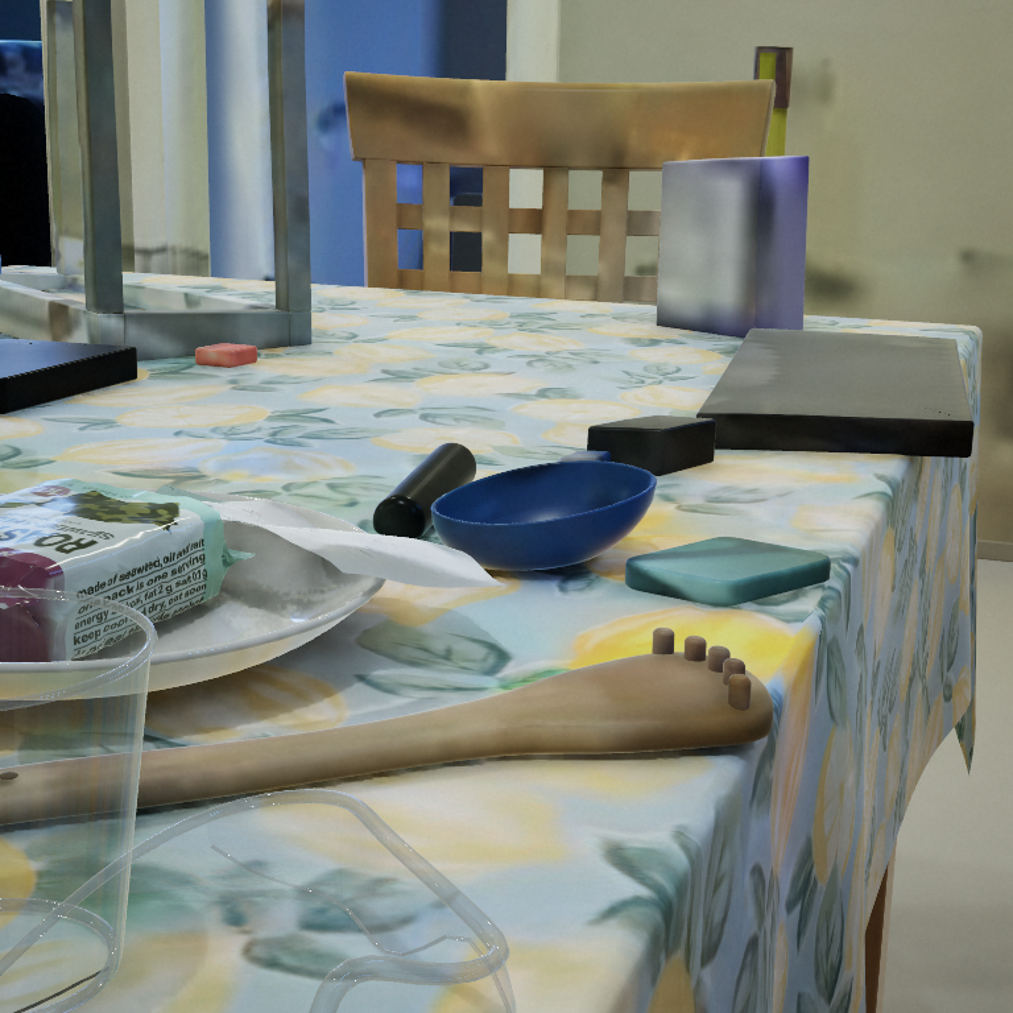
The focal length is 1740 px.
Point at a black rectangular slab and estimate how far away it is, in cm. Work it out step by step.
Location: (789, 400)
Endpoints: (713, 388), (967, 396)
Apparent size = √((967 - 713)² + (396 - 388)²) = 254 px
Actual size ≈ 14.8 cm
Depth = focal length · actual size / apparent size = 1740 · 14.8 / 254 = 101.4 cm
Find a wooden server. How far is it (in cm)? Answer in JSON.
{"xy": [582, 698], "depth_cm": 53.3}
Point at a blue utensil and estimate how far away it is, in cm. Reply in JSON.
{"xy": [541, 528], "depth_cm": 69.3}
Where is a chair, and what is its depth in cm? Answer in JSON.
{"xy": [621, 127], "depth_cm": 174.5}
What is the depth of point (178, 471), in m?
0.88
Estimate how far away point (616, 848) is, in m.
0.47
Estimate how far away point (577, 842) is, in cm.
46.8
